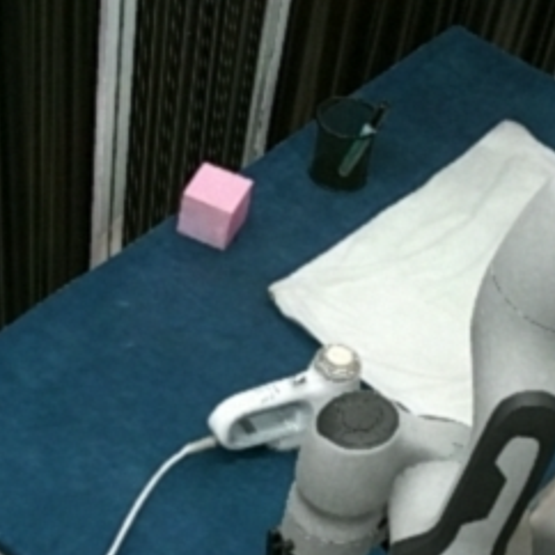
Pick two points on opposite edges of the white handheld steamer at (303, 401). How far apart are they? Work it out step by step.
Real span ~ 18.0 cm
Edges: (224, 445), (361, 369)
Span in the image = sqrt((361 - 224)**2 + (445 - 369)**2) = 157 px
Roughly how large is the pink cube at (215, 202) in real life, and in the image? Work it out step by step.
Real span ~ 9.4 cm
Edges: (201, 240), (227, 172)
Span in the image = sqrt((227 - 201)**2 + (240 - 172)**2) = 73 px
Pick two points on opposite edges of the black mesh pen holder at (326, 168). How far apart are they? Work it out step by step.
Real span ~ 13.0 cm
Edges: (339, 192), (351, 96)
Span in the image = sqrt((351 - 339)**2 + (192 - 96)**2) = 97 px
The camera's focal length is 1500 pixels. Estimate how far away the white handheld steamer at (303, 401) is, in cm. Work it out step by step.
Distance = focal length * real span / span in the image = 1500 * 18.0 / 157 = 172.0 cm
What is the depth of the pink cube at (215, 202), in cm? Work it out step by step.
Distance = focal length * real span / span in the image = 1500 * 9.4 / 73 = 193.2 cm
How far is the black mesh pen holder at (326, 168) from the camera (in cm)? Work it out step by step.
Distance = focal length * real span / span in the image = 1500 * 13.0 / 97 = 201.0 cm
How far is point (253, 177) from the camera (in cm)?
205.5
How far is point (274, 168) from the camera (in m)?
2.073
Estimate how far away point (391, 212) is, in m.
2.024
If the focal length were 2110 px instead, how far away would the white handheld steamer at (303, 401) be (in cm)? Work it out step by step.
Distance = focal length * real span / span in the image = 2110 * 18.0 / 157 = 241.9 cm
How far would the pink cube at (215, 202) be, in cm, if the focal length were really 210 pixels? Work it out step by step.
Distance = focal length * real span / span in the image = 210 * 9.4 / 73 = 27.0 cm
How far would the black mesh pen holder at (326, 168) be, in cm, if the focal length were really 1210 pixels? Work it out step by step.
Distance = focal length * real span / span in the image = 1210 * 13.0 / 97 = 162.2 cm
